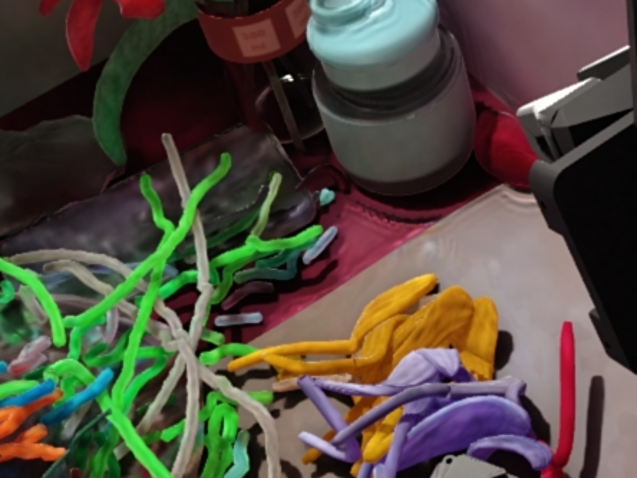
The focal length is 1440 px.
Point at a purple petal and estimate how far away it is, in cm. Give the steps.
Location: (492, 421)
Endpoints: (406, 442), (522, 409)
Size in the image = sqrt((522 - 406)**2 + (442 - 409)**2) = 121 px
Real size ~ 5.3 cm
Depth = focal length * real size / size in the image = 1440 * 5.3 / 121 = 63.1 cm
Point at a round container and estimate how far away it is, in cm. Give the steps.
Location: (436, 119)
Endpoints: (328, 137), (471, 95)
Size in the image = sqrt((471 - 328)**2 + (137 - 95)**2) = 149 px
Real size ~ 7.8 cm
Depth = focal length * real size / size in the image = 1440 * 7.8 / 149 = 75.4 cm
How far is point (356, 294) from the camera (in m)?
0.723
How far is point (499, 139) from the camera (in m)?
0.757
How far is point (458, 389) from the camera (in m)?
0.630
